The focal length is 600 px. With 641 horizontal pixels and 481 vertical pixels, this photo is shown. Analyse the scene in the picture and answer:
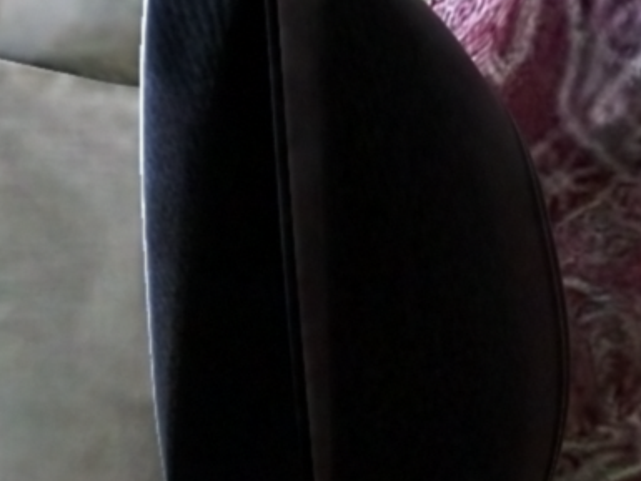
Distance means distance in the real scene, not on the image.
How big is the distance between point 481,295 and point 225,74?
12.6 cm

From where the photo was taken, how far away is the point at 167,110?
0.778ft

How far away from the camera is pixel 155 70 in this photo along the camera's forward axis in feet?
0.757

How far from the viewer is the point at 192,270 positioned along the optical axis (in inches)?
10.16

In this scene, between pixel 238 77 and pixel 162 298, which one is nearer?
pixel 238 77

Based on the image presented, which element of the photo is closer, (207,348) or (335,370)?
(335,370)

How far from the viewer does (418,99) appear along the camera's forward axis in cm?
14.2

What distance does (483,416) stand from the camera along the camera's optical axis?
139 millimetres

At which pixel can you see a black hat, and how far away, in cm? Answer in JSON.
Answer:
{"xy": [432, 300], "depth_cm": 13.2}

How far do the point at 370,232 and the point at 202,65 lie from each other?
4.84 inches

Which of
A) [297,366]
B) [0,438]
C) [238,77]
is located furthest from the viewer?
[0,438]

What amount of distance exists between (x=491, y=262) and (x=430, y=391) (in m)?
0.041

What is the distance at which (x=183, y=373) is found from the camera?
26.3 centimetres

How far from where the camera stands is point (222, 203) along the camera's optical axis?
0.250 m

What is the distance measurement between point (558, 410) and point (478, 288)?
0.057 m

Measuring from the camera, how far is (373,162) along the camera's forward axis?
0.127m

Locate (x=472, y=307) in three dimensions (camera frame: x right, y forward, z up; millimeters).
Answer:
(36, 142, -16)

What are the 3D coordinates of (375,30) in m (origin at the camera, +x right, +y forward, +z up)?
(0.012, 0.136, 0.047)
